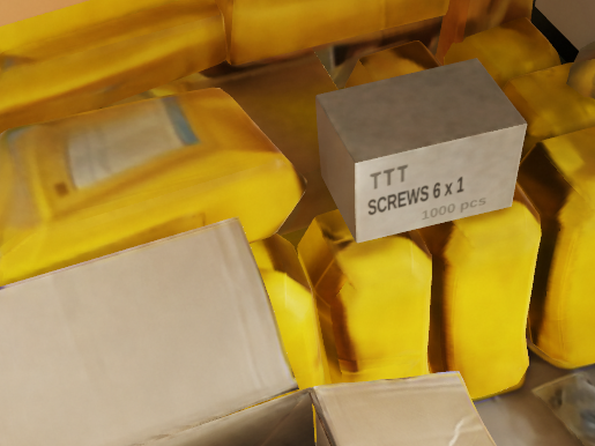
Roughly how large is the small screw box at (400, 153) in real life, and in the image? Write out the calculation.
Physical size ≈ 18.8 cm
Endpoints: (321, 172), (526, 125)
Size in pixels = sqrt((526 - 321)^2 + (172 - 125)^2) = 210 px
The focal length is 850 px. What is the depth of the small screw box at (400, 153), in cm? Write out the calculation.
Distance = focal length * physical size / size in pixels = 850 * 18.8 / 210 = 76.1 cm
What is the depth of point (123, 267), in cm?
70.8
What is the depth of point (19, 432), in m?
0.725
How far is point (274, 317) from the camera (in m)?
0.736
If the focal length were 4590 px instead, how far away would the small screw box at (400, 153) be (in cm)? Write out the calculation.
Distance = focal length * physical size / size in pixels = 4590 * 18.8 / 210 = 410.9 cm
